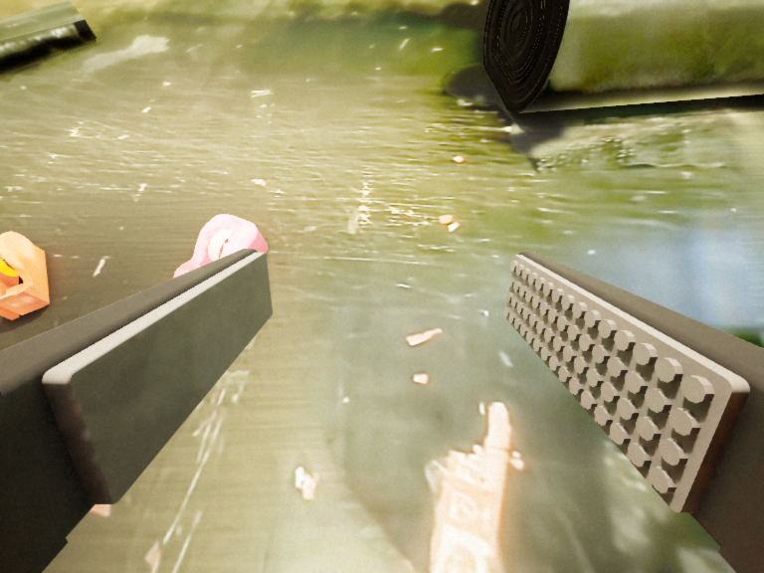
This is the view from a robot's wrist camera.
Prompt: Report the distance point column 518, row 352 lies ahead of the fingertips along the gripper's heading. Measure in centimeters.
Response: 18.6 cm.

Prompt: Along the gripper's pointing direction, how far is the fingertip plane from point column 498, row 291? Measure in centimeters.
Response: 23.9 cm.

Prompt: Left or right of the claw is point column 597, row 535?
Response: Right.

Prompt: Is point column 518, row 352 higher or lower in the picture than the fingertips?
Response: Lower.

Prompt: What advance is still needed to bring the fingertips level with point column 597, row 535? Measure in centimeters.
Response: 7.5 cm.

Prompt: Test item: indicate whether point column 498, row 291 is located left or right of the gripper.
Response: Right.

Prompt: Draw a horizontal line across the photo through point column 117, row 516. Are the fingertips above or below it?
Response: Above.

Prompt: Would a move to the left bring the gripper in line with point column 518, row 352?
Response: No.

